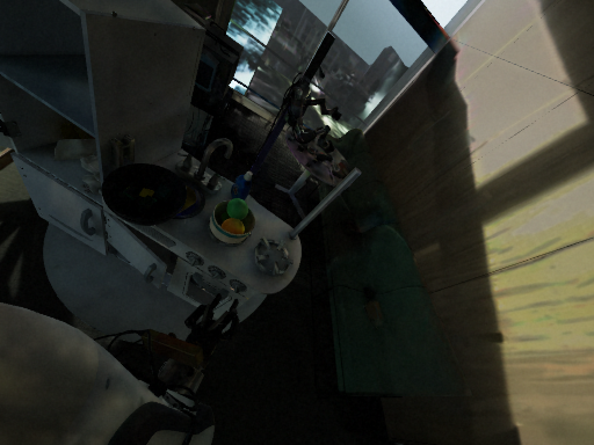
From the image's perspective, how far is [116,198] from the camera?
51.4 centimetres

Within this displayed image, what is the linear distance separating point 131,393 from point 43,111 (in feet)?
2.481

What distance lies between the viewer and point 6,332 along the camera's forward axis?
12.8cm

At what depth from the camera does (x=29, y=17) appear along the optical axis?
42.7 centimetres

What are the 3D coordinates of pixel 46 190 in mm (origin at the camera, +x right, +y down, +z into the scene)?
(-732, -93, 611)

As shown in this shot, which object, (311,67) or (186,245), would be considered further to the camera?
(311,67)

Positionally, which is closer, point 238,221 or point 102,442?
point 102,442

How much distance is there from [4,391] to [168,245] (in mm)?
526

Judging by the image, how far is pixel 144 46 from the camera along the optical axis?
1.309 feet

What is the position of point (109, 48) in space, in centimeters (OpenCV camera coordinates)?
(-31.3, -29.2, 34.9)

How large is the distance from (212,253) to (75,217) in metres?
0.473

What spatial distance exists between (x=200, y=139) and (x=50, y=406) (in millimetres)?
2255

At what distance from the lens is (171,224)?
0.581m

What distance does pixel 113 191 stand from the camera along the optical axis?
1.666ft

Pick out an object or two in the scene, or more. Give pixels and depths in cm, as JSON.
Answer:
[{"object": "green toy fruit", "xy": [236, 204], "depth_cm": 58.7}, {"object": "orange toy fruit", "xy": [234, 225], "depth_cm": 58.1}, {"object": "black bowl", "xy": [163, 175], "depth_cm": 57.8}]

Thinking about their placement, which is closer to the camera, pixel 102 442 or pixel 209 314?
pixel 102 442

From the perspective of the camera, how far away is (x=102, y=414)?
0.611ft

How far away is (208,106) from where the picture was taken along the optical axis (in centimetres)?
178.1
